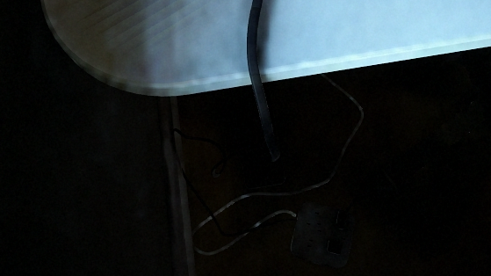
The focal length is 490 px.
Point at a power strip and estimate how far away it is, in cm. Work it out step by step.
Location: (318, 236)
Endpoints: (316, 263), (330, 206)
Size in the image = √((330 - 316)² + (263 - 206)²) = 59 px
Actual size ≈ 10.6 cm
Depth = focal length · actual size / size in the image = 490 · 10.6 / 59 = 88.0 cm
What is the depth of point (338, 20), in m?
0.280
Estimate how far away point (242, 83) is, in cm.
27.7
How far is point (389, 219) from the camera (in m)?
0.952
